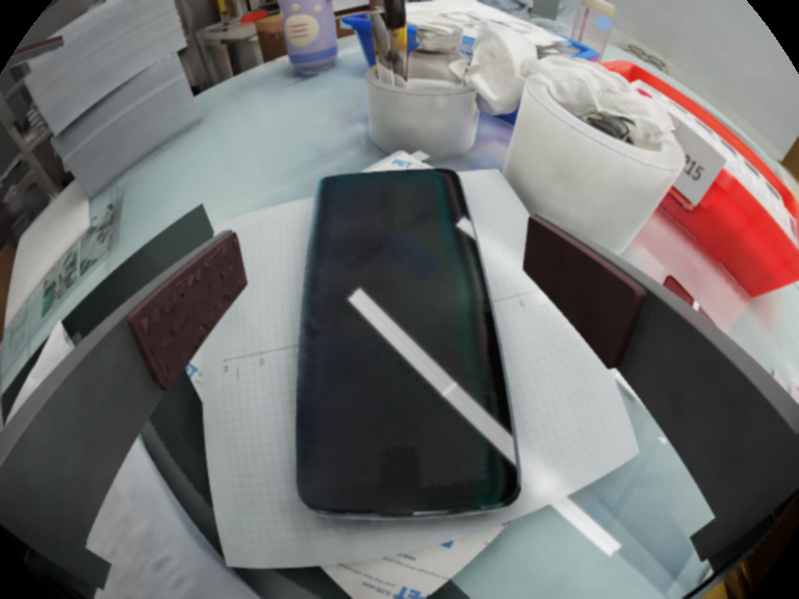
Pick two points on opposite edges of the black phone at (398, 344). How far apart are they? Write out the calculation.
Physical size ≈ 7.3 cm
Edge pixels: (298, 349), (501, 340)
Size in pixels = √((501 - 298)² + (349 - 340)²) = 203 px
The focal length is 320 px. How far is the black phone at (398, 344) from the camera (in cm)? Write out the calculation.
Distance from the camera = focal length × physical size / size in pixels = 320 × 7.3 / 203 = 11.5 cm
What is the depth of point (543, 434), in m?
0.108
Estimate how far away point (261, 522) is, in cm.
9.2
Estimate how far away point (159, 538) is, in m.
0.089
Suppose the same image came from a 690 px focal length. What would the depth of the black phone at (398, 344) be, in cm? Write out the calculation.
Distance from the camera = focal length × physical size / size in pixels = 690 × 7.3 / 203 = 24.8 cm
